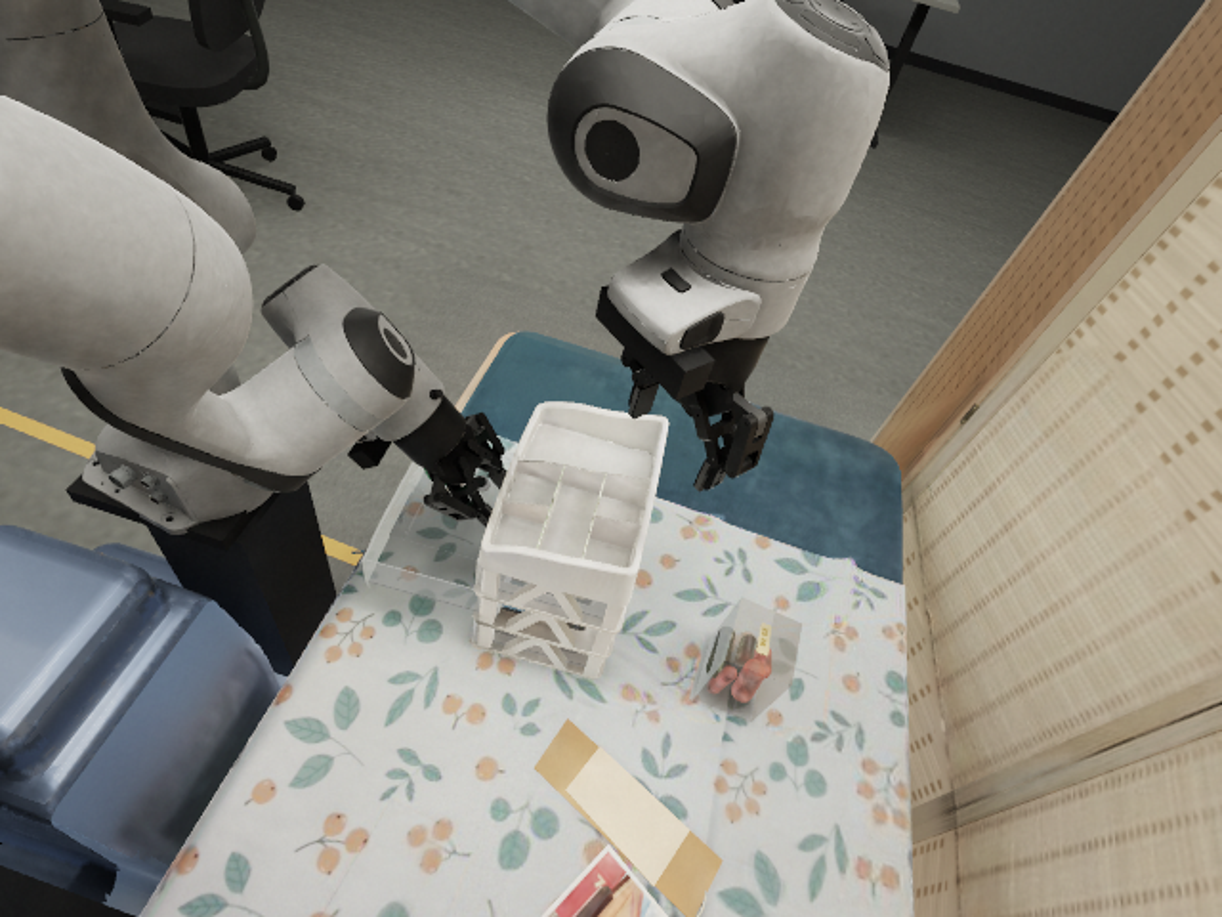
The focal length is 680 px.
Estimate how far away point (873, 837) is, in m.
0.75
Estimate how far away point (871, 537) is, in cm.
103.4
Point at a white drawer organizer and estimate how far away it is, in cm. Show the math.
Position in the image: (568, 472)
Opposite edges: (477, 647), (545, 403)
Apparent span = sqrt((545 - 477)**2 + (647 - 403)**2) = 253 px
Real span ~ 29.6 cm
Depth = focal length * real span / apparent span = 680 * 29.6 / 253 = 79.6 cm
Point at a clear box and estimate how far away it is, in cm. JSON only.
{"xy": [741, 652], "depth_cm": 74.0}
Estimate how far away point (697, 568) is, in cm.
94.0
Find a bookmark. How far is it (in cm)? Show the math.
Position in the image: (592, 791)
Opposite edges: (549, 745), (707, 891)
Apparent span = sqrt((707 - 549)**2 + (891 - 745)**2) = 215 px
Real span ~ 21.6 cm
Depth = focal length * real span / apparent span = 680 * 21.6 / 215 = 68.3 cm
